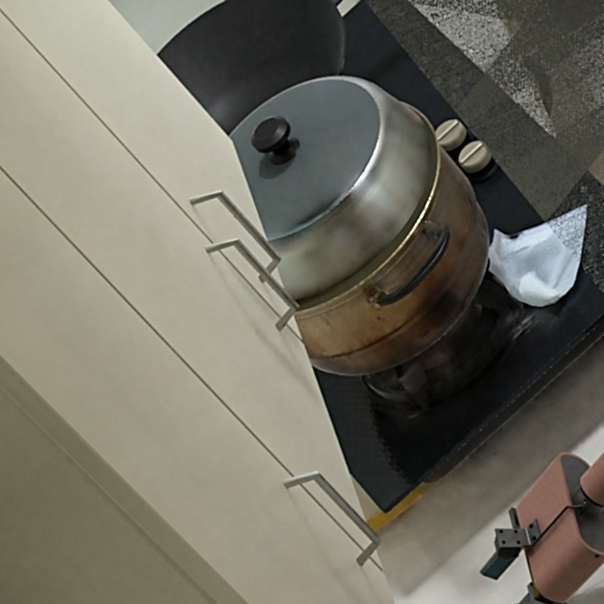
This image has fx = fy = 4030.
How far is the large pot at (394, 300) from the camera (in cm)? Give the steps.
True span ≈ 26.3 cm
Edges: (343, 374), (456, 164)
Apparent span = √((456 − 343)² + (374 − 164)²) = 238 px
Depth = focal length × true span / apparent span = 4030 × 26.3 / 238 = 445.3 cm
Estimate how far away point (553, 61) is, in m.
2.30
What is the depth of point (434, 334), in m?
4.43
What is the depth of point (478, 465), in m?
4.58
